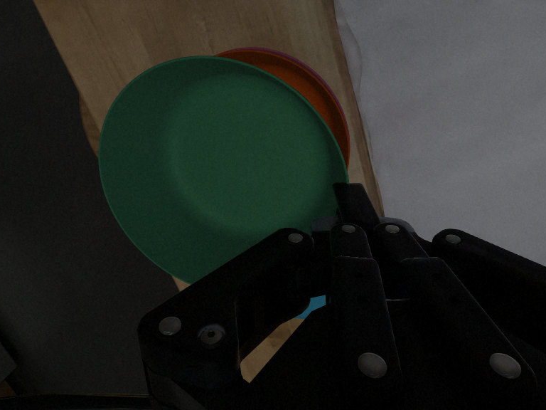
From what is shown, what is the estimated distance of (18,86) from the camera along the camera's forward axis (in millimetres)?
1487

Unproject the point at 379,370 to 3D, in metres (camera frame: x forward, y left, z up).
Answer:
(0.070, -0.020, -0.031)

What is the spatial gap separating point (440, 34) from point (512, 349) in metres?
0.22

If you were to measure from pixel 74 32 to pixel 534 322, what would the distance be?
0.33 metres

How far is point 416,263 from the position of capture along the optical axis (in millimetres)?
100

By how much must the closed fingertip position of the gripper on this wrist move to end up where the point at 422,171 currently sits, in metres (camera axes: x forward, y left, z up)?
(0.104, -0.077, 0.024)

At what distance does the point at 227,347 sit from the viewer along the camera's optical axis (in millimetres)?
82

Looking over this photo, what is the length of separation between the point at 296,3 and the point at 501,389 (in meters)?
0.24

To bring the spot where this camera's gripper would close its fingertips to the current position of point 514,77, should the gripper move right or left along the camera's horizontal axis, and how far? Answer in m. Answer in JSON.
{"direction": "right", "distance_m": 0.121}

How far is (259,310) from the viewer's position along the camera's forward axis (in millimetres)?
108

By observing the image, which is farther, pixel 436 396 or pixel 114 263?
pixel 114 263

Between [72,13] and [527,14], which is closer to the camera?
[527,14]

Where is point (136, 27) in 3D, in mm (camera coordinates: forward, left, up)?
(277, 98, 128)

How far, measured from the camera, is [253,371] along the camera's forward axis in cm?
41.3

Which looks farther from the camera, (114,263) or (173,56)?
(114,263)

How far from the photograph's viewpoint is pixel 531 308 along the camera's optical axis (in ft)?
0.37

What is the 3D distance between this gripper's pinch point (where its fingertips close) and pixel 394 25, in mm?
139

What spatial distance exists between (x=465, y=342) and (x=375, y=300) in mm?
20

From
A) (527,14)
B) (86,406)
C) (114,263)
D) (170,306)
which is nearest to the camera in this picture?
(170,306)

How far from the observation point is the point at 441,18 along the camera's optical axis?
0.23 meters

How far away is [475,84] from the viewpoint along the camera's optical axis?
0.24 metres

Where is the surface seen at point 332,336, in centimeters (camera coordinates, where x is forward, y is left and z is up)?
(8.7, -1.4, -3.0)

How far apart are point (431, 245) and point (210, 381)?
8.0 centimetres

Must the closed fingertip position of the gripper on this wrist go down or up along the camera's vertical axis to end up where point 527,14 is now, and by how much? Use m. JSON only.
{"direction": "up", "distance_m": 0.112}

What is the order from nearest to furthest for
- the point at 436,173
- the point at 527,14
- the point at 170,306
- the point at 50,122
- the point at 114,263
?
the point at 170,306 < the point at 527,14 < the point at 436,173 < the point at 50,122 < the point at 114,263

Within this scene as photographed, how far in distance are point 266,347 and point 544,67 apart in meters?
0.33

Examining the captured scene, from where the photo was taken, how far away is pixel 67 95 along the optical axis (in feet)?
4.78
